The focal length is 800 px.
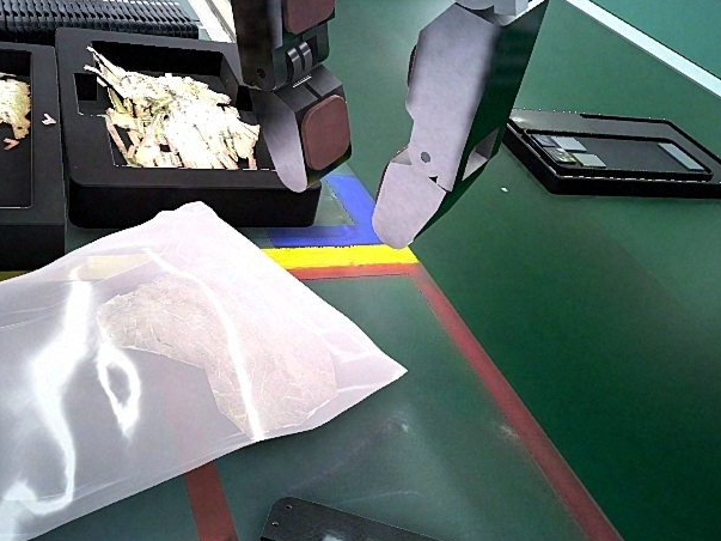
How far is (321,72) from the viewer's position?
0.375 metres

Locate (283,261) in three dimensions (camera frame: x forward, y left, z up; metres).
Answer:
(0.420, 0.040, 0.005)

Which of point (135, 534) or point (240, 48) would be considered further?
point (240, 48)

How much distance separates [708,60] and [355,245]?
0.706m

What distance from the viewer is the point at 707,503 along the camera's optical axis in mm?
347

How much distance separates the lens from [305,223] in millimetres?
450

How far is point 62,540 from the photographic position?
26.3 centimetres

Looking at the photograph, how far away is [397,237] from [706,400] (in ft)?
0.609

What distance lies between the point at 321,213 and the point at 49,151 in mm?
150

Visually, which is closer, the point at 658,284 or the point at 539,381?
the point at 539,381

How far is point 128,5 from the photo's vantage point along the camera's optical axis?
626 mm

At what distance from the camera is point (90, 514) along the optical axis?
0.273 m

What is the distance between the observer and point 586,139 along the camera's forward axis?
0.634 metres

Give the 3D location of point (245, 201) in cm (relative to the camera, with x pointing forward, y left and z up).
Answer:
(42.9, 6.1, 3.7)

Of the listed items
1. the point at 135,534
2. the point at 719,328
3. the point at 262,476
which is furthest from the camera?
the point at 719,328

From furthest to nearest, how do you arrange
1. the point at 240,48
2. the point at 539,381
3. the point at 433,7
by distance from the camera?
1. the point at 433,7
2. the point at 539,381
3. the point at 240,48

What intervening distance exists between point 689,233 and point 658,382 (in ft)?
0.627

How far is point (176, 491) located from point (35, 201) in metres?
0.161

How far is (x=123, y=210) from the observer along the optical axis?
40.7cm

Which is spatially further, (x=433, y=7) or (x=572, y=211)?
(x=433, y=7)

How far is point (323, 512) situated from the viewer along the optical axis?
0.941 ft

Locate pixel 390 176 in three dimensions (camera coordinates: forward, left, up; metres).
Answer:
(0.339, -0.013, 0.040)

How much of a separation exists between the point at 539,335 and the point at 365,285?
0.096m
